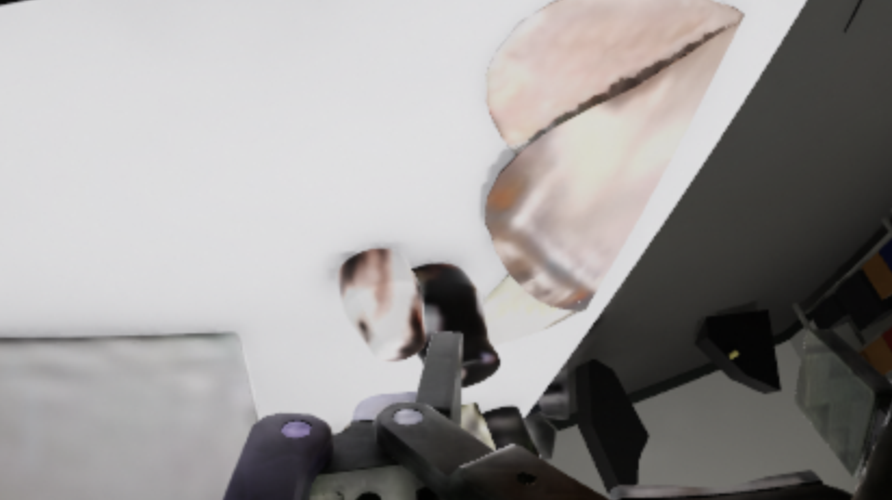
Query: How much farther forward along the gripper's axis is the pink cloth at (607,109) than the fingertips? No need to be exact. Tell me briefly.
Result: Roughly 16 centimetres ahead of the tips.
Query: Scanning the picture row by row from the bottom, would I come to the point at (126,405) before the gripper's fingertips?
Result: Yes.
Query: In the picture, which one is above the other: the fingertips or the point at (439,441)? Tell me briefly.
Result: The fingertips appear above the point at (439,441) in the picture.
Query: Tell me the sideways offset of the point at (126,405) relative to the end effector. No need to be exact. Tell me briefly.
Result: Best guess: 24 centimetres left.
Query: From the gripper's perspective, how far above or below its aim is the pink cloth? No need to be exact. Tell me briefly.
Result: Nudge it 5 centimetres up.
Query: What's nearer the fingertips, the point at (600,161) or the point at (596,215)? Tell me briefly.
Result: The point at (600,161).
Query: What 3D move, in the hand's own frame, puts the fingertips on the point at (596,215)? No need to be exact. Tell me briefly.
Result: Go 2 centimetres right, 2 centimetres down and 24 centimetres forward.
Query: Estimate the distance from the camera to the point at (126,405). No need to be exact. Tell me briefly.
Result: Depth: 29 centimetres.
